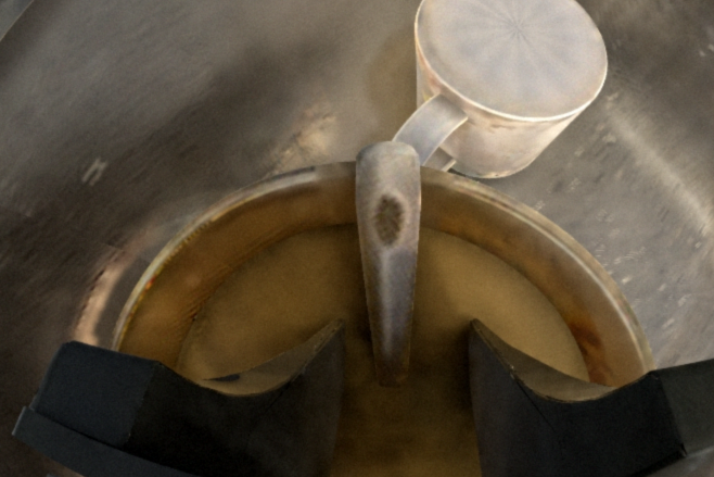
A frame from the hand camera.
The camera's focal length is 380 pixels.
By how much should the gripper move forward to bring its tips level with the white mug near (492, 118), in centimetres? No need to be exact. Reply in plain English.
Only counting the approach direction, the white mug near (492, 118) is forward of the fingertip plane by 4 cm.
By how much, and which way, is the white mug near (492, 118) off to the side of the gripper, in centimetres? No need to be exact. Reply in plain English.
Lining my fingers up with the white mug near (492, 118) takes a sideways move of 3 cm right.
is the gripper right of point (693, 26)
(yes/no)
no
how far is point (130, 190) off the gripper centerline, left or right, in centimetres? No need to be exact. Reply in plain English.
The side offset from the fingertips to point (130, 190) works out to 13 cm left.
